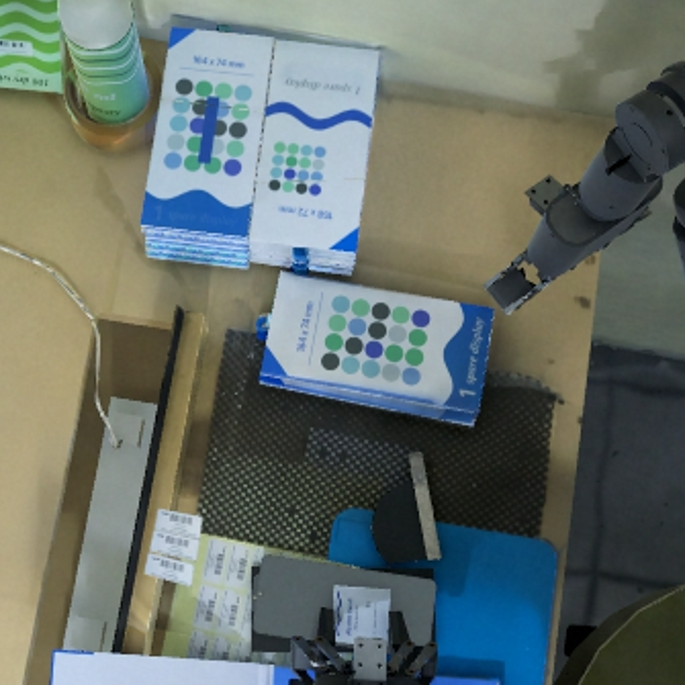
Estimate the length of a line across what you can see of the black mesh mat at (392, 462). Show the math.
Real size ≈ 32.6 cm
Edge pixels: (210, 434), (547, 486)
Size in the image = √((547 − 210)² + (486 − 434)²) = 341 px
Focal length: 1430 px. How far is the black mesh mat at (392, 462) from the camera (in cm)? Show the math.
Depth = focal length × real size ÷ size in the image = 1430 × 32.6 ÷ 341 = 136.7 cm
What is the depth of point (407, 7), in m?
1.32
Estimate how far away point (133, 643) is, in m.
1.29
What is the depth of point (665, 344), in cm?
216.9
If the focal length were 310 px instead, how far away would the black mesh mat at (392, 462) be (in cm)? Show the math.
Depth = focal length × real size ÷ size in the image = 310 × 32.6 ÷ 341 = 29.6 cm
